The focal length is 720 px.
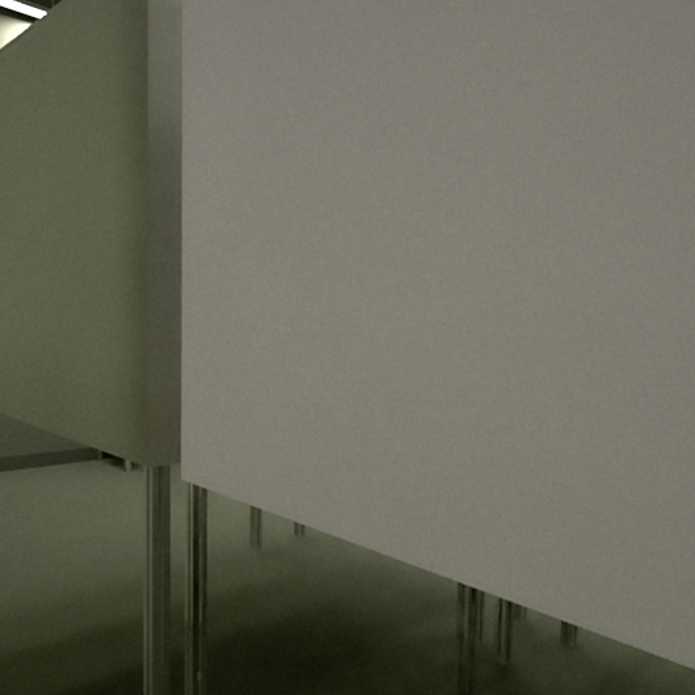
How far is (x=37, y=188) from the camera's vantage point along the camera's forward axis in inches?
71.50

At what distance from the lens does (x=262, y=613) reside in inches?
93.19

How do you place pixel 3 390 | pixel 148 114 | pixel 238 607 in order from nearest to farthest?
pixel 148 114
pixel 3 390
pixel 238 607

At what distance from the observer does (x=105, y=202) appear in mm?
1521

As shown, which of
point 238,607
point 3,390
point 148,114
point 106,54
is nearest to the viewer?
point 148,114

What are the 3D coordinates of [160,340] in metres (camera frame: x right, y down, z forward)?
(-0.360, -0.012, 1.408)

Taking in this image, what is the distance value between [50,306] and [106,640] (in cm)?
105.6

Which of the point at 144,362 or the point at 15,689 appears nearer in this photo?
the point at 144,362

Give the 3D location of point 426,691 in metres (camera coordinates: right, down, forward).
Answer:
(0.212, 0.917, 1.868)

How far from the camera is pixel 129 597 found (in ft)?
8.178

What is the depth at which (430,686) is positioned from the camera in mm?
1895

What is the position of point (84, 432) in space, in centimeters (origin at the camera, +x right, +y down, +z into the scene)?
(-58.8, 19.2, 163.3)

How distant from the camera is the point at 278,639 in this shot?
2.175m

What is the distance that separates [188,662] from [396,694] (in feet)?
2.497

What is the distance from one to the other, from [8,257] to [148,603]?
106.3cm

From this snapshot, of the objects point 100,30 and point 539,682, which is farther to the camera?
point 539,682

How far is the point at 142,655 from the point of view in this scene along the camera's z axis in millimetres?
2071

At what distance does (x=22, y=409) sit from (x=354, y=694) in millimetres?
1155

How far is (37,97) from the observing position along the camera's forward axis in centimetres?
180.0

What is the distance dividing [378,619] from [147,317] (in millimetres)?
1412

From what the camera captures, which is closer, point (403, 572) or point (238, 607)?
point (238, 607)

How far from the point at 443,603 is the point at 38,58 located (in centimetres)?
202.6

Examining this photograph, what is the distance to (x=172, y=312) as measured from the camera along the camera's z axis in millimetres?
1422
